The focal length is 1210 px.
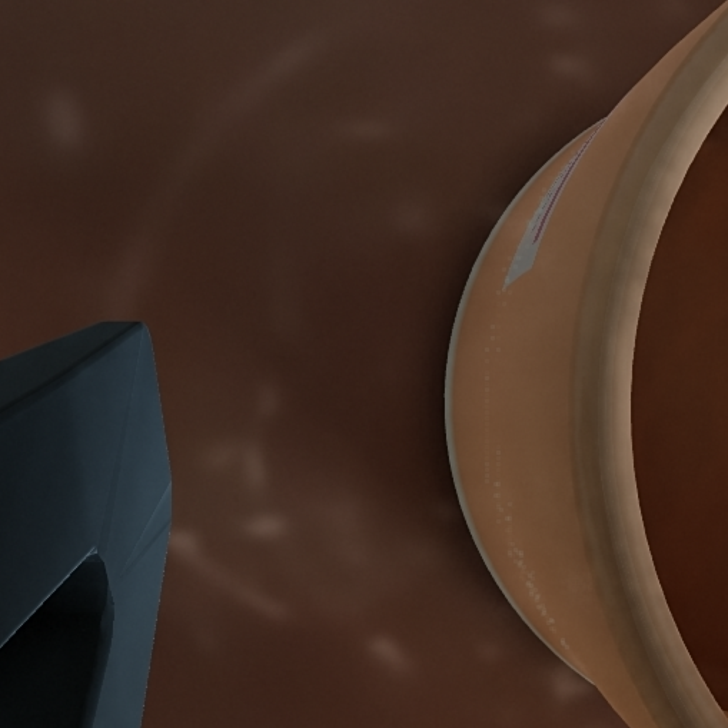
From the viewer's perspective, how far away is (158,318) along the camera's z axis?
185mm

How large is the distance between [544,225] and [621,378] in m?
0.034

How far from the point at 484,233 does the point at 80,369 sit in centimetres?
12.9

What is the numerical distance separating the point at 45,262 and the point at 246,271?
31 millimetres

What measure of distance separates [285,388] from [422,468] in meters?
0.024

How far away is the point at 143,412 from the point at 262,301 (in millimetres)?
113

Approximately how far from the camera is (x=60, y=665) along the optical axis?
6.4 centimetres

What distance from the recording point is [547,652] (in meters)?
0.180

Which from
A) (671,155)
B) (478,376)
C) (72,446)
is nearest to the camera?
(72,446)

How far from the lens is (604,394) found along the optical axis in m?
0.081

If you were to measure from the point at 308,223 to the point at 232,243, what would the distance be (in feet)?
0.039

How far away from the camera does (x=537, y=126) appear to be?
18.2 centimetres

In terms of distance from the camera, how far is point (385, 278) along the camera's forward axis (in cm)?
18.3

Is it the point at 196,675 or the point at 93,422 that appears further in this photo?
the point at 196,675

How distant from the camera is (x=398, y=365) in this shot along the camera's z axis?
0.600 ft

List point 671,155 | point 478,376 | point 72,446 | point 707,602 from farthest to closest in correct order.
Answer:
point 707,602 > point 478,376 > point 671,155 > point 72,446

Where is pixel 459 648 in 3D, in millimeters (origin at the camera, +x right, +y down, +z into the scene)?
(14, 42, 181)

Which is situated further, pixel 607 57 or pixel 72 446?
pixel 607 57

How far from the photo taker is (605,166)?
89mm

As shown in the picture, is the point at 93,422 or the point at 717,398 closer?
the point at 93,422

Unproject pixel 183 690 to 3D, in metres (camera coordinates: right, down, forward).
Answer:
(-0.027, 0.049, 0.184)

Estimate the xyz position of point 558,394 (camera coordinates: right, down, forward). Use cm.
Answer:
(1.4, 0.2, 8.6)

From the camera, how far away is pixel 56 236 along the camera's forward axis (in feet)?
0.613
